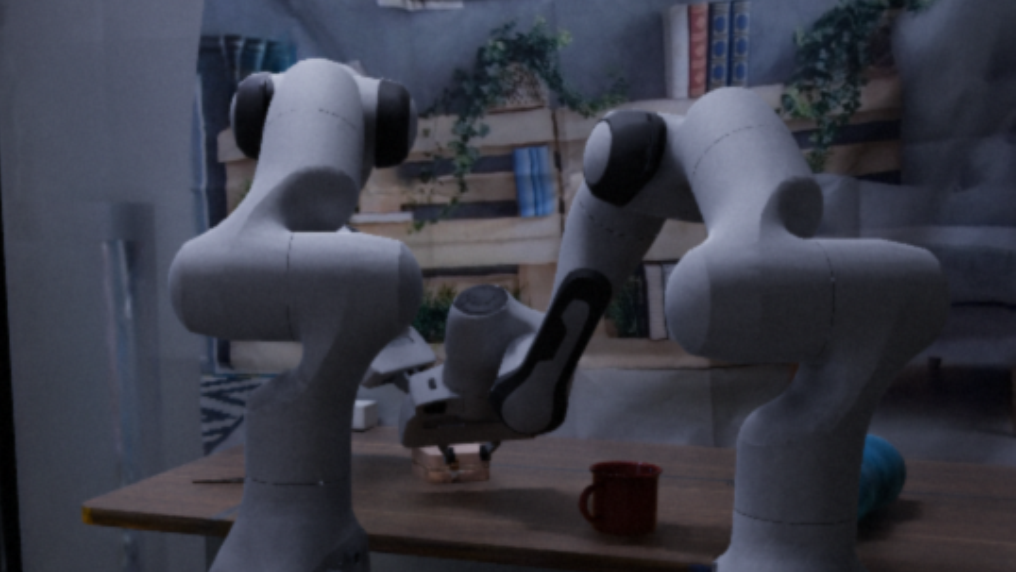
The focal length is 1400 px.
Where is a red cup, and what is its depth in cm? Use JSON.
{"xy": [627, 486], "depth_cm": 174.6}
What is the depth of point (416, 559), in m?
3.364
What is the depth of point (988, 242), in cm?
215.6
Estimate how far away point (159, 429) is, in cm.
354.3
